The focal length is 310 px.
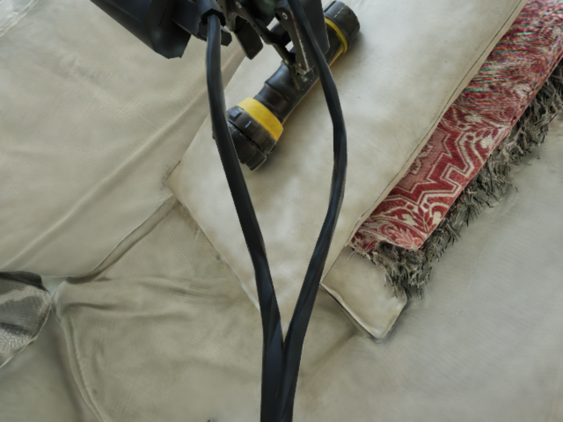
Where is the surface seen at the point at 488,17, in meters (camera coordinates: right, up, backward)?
(0.212, 0.199, -0.319)

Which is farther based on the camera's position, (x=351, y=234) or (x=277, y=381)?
(x=351, y=234)

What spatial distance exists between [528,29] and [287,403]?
0.492 metres

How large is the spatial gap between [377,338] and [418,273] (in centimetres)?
10.0

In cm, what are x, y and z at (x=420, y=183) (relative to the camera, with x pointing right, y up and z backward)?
(17.1, 3.4, -38.2)

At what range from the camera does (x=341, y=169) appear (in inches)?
4.72

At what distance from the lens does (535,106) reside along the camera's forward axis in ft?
1.271

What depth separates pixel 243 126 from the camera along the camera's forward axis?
333 millimetres

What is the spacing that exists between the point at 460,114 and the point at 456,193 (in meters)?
0.105

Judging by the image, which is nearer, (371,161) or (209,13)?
(209,13)

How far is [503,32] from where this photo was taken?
345mm

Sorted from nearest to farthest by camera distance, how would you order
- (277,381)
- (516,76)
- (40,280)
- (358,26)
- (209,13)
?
1. (277,381)
2. (209,13)
3. (358,26)
4. (516,76)
5. (40,280)

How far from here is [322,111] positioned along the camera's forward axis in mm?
358

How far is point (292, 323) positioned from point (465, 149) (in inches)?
15.21

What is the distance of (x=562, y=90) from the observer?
40.0 centimetres

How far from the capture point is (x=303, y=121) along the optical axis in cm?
36.5

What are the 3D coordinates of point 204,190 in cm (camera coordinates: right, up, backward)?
(-10.6, 2.9, -43.0)

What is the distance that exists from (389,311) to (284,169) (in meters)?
0.225

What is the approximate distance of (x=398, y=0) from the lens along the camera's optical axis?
0.334 meters

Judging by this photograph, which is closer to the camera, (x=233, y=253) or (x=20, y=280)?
(x=233, y=253)

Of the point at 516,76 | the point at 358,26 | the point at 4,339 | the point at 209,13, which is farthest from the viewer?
the point at 4,339

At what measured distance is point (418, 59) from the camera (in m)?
0.328

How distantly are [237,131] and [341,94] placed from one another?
0.125 metres
